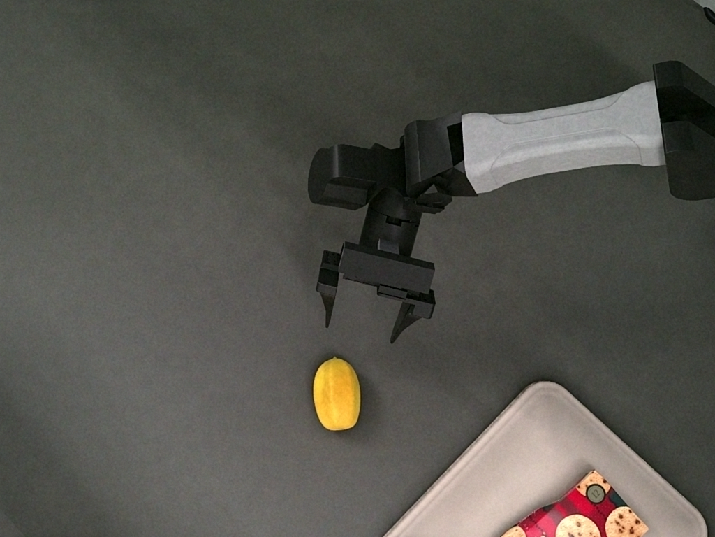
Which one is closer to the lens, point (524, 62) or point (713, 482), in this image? Going with point (713, 482).
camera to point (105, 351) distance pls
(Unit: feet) Around 4.1 ft.
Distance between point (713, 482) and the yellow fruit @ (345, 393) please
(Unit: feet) ~1.4 ft
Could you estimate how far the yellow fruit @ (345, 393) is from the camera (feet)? 3.9 ft, roughly.
